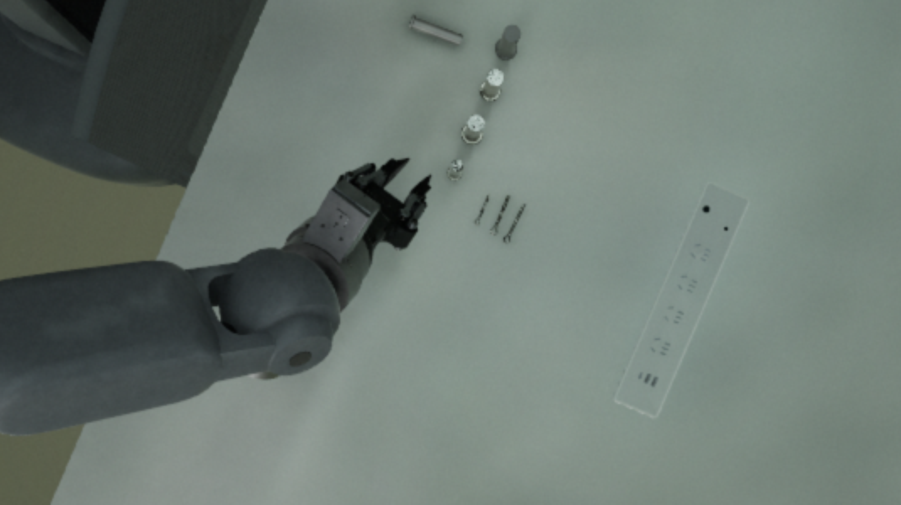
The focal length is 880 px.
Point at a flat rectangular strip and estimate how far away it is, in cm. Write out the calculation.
Pixel: (684, 302)
Opposite edges: (634, 408), (729, 189)
Size in pixels = sqrt((729 - 634)**2 + (408 - 189)**2) = 239 px
Physical size ~ 29.1 cm
Depth = focal length * physical size / size in pixels = 880 * 29.1 / 239 = 107.1 cm
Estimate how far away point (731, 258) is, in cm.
107.5
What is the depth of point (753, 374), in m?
1.08
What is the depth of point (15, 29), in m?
1.39
